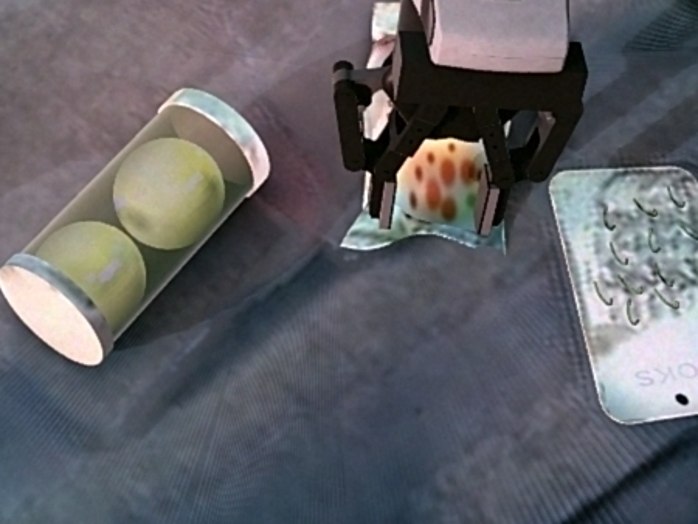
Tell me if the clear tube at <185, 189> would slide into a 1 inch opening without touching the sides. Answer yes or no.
no
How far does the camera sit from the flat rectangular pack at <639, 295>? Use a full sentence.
The estimated depth of the flat rectangular pack at <639, 295> from the camera is 38.7 inches.
